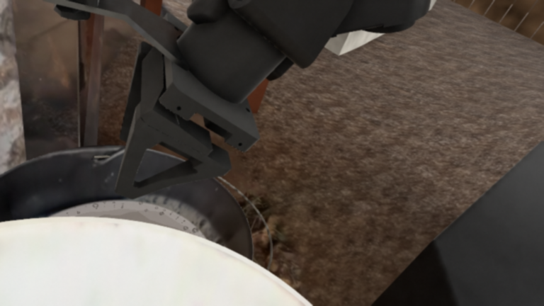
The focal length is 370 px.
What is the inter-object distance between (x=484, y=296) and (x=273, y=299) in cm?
23.2

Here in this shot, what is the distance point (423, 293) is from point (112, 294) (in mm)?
283

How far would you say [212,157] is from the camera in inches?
9.21

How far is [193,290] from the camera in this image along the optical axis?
220 millimetres

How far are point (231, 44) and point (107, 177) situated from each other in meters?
0.295

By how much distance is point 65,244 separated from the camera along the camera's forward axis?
0.188 meters

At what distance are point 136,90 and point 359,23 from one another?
16.4 centimetres

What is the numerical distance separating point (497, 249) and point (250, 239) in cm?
25.9

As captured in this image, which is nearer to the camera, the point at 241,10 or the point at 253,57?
the point at 241,10

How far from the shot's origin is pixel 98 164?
1.374ft

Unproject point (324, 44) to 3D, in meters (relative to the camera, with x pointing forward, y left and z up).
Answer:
(0.211, -0.030, 0.062)

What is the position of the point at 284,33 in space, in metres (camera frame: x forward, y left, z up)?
(0.201, -0.007, 0.064)

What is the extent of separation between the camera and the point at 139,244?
0.664 feet

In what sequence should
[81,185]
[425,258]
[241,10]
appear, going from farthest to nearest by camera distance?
[81,185] > [425,258] > [241,10]

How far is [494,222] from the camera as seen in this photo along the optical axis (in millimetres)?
428

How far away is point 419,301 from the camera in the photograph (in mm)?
362

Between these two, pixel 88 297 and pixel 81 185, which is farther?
pixel 81 185

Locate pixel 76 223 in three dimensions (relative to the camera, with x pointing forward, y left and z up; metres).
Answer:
(0.185, 0.097, -0.035)

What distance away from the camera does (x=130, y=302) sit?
22.4cm

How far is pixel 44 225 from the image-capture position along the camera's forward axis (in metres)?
0.177

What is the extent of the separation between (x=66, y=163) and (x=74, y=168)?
0.045ft

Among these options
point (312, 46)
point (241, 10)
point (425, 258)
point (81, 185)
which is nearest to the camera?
point (241, 10)
